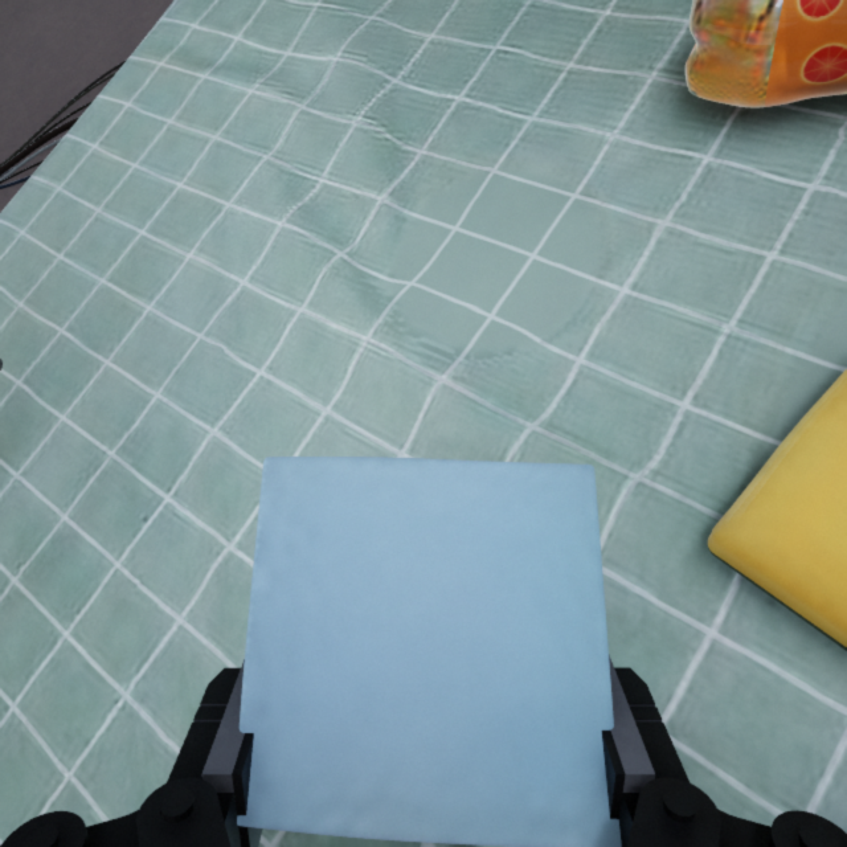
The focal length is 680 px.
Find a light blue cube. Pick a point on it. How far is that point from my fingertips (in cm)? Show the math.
Where the fingertips would meet: pixel (427, 679), depth ≈ 15.0 cm
Light blue cube: pixel (461, 733), depth ≈ 12.2 cm
Ahead = object depth - fingertip depth = 12.2 - 15.0 = -2.8 cm
Right of the fingertips ≈ 0.6 cm
Down from the fingertips ≈ -0.1 cm
Total distance = √(ahead² + right² + down²) = √((-2.8)² + 0.6² + (-0.1)²) = 2.9 cm
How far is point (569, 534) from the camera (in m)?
0.137
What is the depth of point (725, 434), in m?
0.265
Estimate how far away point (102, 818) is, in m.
0.283
